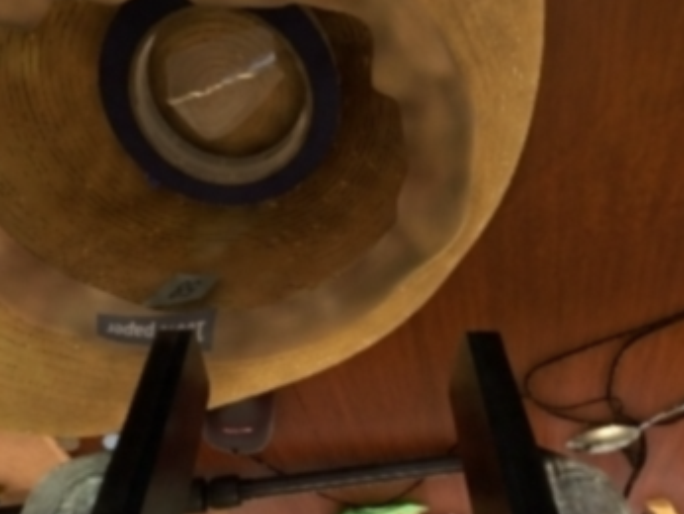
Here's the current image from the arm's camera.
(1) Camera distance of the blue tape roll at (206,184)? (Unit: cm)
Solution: 26.0 centimeters
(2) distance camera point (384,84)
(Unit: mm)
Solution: 176 millimeters
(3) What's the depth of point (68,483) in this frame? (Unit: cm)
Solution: 7.5 centimeters
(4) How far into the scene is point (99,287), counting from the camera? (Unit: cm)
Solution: 23.7 centimeters
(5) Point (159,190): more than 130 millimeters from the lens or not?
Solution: yes
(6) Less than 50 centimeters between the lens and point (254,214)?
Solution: yes
